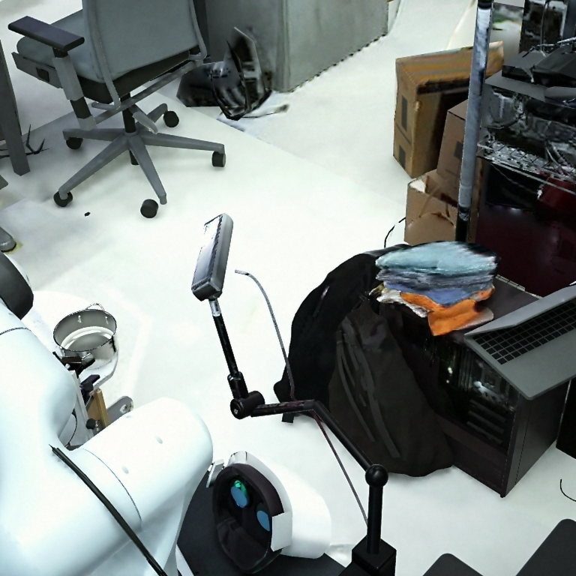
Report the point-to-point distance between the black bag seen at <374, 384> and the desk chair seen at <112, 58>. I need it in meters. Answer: 1.48 meters
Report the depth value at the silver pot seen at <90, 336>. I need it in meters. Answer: 1.90 meters
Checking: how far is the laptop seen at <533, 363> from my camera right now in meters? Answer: 1.96 meters
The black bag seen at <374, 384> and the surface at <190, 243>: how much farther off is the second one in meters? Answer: 0.96 meters
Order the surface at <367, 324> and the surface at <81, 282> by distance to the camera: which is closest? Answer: the surface at <367, 324>
